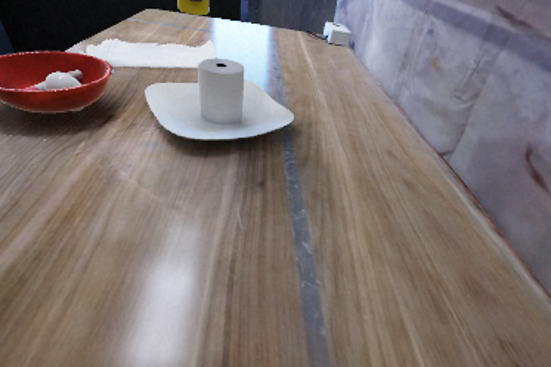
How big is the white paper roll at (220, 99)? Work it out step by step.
True size ≈ 9.8 cm
Endpoints: (220, 59), (220, 123)
Size in the image = 123 − 59 = 64 px
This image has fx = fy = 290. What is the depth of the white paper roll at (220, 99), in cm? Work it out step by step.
Distance = focal length × true size ÷ size in the image = 290 × 9.8 ÷ 64 = 44.4 cm
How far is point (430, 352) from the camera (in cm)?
23.6
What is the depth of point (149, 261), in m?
0.26
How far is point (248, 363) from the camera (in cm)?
21.1
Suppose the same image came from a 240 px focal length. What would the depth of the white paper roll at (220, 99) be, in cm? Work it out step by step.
Distance = focal length × true size ÷ size in the image = 240 × 9.8 ÷ 64 = 36.8 cm
